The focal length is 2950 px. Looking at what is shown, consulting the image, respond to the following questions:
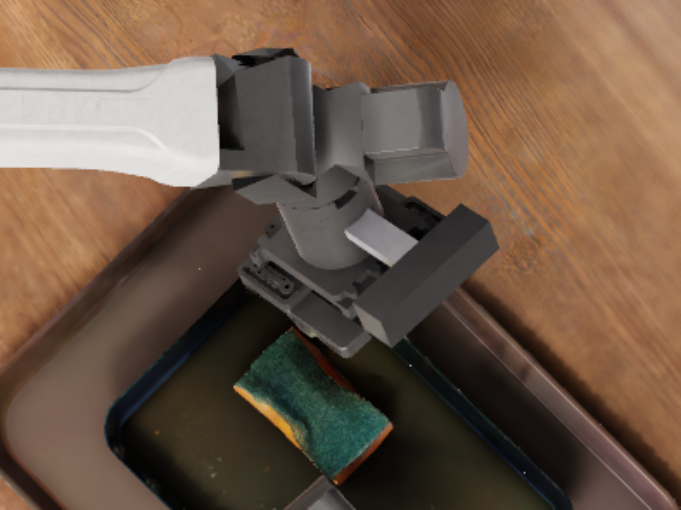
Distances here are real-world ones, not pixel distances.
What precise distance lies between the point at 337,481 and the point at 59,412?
0.616 ft

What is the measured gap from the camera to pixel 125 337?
6.342 feet

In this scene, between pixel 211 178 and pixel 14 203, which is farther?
pixel 14 203

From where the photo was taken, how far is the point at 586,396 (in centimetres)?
193.4

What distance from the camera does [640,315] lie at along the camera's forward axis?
1943 millimetres

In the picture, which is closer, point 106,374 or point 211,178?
point 211,178

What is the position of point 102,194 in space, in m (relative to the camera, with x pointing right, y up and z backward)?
(-0.157, 0.040, -1.951)

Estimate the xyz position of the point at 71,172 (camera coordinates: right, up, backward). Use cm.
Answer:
(-17.7, 5.5, -195.3)

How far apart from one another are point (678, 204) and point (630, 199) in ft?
0.11

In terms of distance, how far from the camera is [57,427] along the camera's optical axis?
1.92m

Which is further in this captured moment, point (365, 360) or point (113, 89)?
point (365, 360)

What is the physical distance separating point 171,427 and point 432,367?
176 mm

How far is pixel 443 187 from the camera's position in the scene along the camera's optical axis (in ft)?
6.41

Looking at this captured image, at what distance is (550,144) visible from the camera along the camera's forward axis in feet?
6.43

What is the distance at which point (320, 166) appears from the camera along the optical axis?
1.69 meters

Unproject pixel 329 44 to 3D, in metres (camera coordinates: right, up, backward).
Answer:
(-0.007, 0.140, -1.969)

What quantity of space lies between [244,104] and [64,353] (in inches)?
14.01

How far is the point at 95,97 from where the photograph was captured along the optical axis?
160.1cm

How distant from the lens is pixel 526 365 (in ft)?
6.30

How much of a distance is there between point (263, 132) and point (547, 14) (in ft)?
1.30

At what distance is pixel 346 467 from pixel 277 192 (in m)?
0.29
